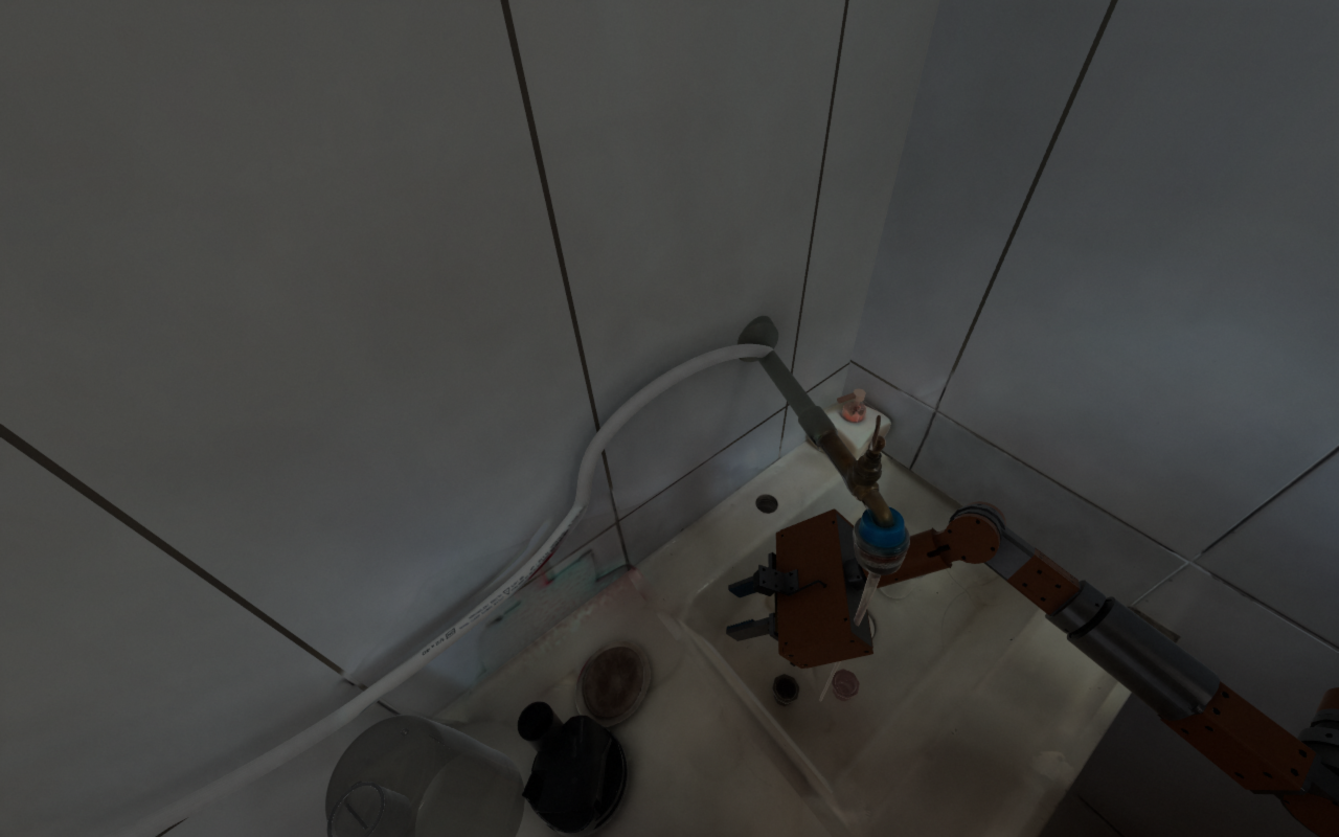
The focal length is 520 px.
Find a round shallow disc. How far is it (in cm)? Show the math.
Position in the image: (605, 692)
Edges: (582, 666), (644, 697)
Size in the image = √((644 - 582)² + (697 - 666)²) = 69 px
Physical size ≈ 8.7 cm
Depth = focal length × physical size / size in the image = 520 × 8.7 / 69 = 65.6 cm
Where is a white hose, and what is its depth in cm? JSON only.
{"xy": [205, 797], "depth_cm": 38.8}
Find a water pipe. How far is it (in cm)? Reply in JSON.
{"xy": [823, 428], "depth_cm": 49.7}
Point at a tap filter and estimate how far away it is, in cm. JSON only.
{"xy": [888, 546], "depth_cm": 43.1}
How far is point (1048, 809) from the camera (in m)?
0.520
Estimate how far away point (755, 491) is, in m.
0.822
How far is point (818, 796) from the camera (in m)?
0.558
